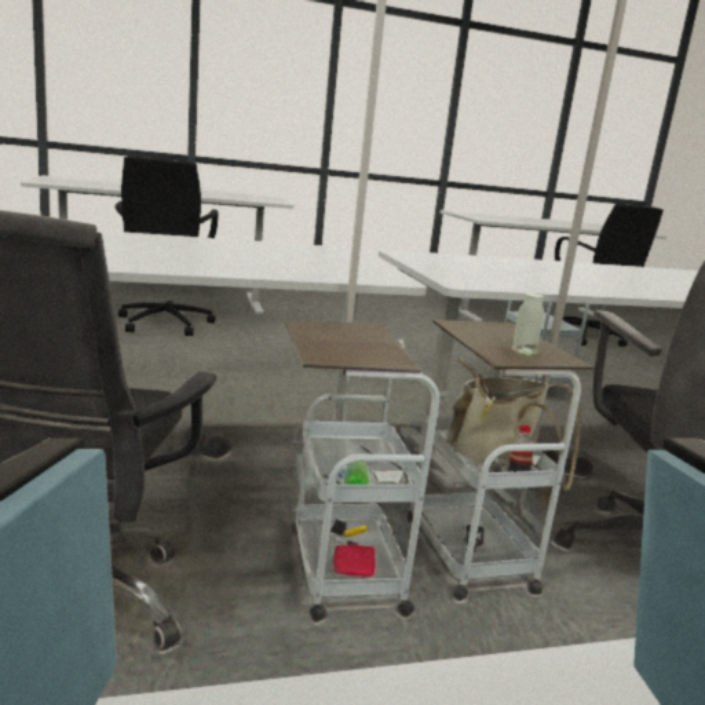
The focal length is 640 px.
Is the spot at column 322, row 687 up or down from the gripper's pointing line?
You'd move down.
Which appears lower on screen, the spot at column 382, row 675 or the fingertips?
In the photo, the spot at column 382, row 675 appears lower than the fingertips.
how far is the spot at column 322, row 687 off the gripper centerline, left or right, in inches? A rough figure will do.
Left: 1 inch.
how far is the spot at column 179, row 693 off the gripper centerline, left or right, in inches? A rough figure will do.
Left: 5 inches.
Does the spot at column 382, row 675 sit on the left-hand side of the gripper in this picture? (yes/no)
No.
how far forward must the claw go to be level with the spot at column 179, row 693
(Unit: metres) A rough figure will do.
0.31 metres.
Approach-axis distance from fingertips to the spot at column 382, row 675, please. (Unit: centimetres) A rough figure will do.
34 centimetres.
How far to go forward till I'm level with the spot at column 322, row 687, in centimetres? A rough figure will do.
33 centimetres.
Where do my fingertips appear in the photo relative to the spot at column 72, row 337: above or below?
The fingertips appear below the spot at column 72, row 337 in the photo.
